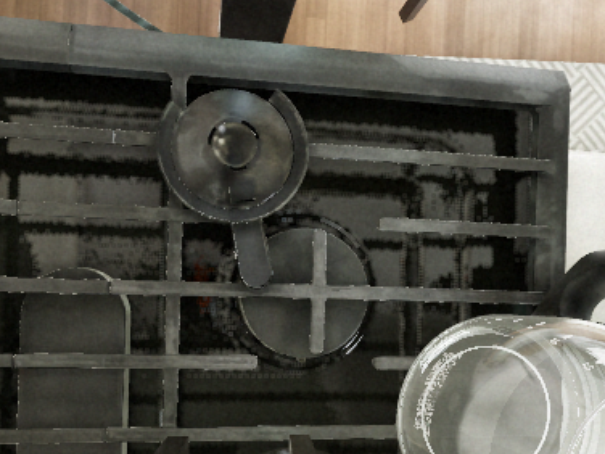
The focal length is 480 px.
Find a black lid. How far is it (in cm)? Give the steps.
Location: (235, 147)
Edge pixels: (170, 189), (297, 189)
Apparent size = 297 - 170 = 127 px
True size ≈ 8.8 cm
Distance from the camera = focal length × true size / apparent size = 480 × 8.8 / 127 = 33.3 cm
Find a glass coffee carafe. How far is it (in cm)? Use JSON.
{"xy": [562, 406], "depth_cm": 23.1}
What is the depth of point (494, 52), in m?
1.373
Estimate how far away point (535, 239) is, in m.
0.373
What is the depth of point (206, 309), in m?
0.398
